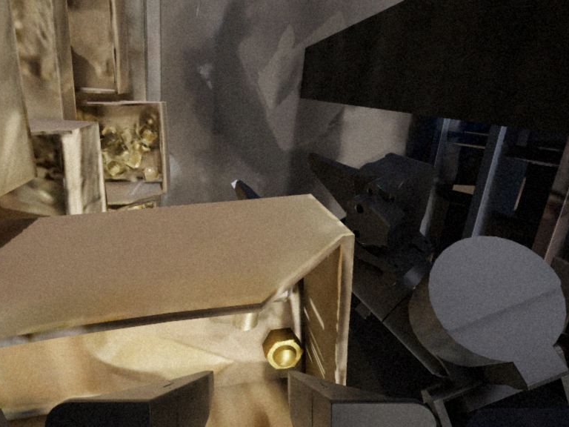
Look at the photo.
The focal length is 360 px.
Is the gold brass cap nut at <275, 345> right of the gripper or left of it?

right

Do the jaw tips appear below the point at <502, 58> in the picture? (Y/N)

Y

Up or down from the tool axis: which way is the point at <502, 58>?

up

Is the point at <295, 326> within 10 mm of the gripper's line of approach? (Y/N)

N

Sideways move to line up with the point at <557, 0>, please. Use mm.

right: 214 mm

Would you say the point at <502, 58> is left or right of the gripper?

right

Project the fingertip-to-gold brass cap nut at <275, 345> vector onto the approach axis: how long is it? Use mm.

47 mm

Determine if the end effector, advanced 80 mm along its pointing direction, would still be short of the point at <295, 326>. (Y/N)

N

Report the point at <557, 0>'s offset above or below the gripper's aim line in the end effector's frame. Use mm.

up: 224 mm

